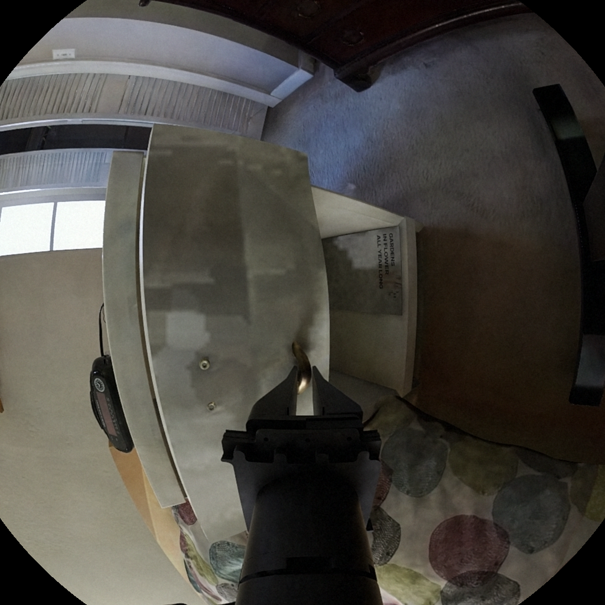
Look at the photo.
the spot at column 200, row 513 distance to camera ... 0.174 meters
camera range to the spot at column 339, row 270 ... 0.717 meters
farther item, the spot at column 400, row 284 vs the spot at column 410, row 555 ... the spot at column 400, row 284
measured distance the spot at column 377, row 574 to the spot at column 200, row 513 ... 0.381 meters
the spot at column 321, row 274 distance to camera ... 0.223 meters
closest between the spot at column 265, row 362 and the spot at column 377, row 574 ... the spot at column 265, row 362
